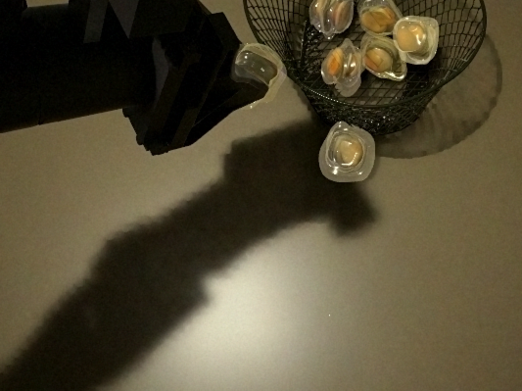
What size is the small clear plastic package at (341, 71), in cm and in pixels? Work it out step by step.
True size ≈ 4.1 cm
Opposite edges: (329, 84), (361, 52)
Size in the image = sqrt((361 - 329)^2 + (84 - 52)^2) = 45 px
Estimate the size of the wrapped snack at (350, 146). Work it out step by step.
True size ≈ 5.3 cm
Opposite edges: (338, 182), (357, 126)
Size in the image = sqrt((357 - 338)^2 + (182 - 126)^2) = 59 px
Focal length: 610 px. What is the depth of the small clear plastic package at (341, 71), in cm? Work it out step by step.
Distance from the camera = focal length * true size / size in the image = 610 * 4.1 / 45 = 55.6 cm
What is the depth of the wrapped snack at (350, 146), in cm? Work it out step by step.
Distance from the camera = focal length * true size / size in the image = 610 * 5.3 / 59 = 54.8 cm
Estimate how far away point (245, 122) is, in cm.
57.2
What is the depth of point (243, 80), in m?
0.365
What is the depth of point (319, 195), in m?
0.549
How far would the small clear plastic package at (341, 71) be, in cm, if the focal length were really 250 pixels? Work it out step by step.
Distance from the camera = focal length * true size / size in the image = 250 * 4.1 / 45 = 22.8 cm
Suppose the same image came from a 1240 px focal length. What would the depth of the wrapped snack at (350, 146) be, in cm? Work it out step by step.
Distance from the camera = focal length * true size / size in the image = 1240 * 5.3 / 59 = 111.4 cm
